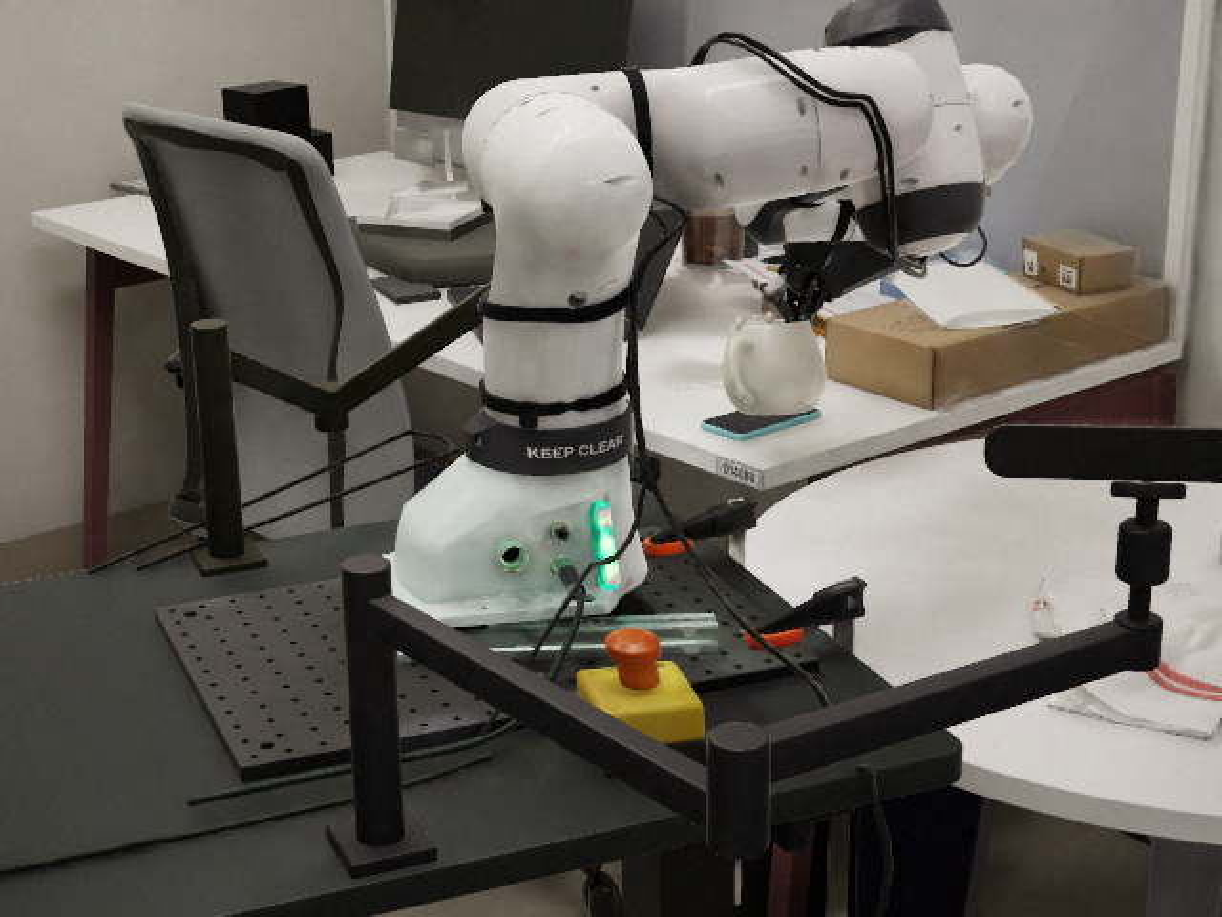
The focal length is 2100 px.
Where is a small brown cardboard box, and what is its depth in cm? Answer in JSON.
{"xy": [1085, 256], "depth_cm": 266.0}
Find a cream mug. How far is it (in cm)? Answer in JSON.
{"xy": [758, 352], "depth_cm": 229.8}
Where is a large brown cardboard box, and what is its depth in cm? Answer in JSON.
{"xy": [934, 369], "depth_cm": 249.4}
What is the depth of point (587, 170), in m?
1.466
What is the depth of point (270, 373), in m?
1.838
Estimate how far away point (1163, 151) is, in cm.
270.1
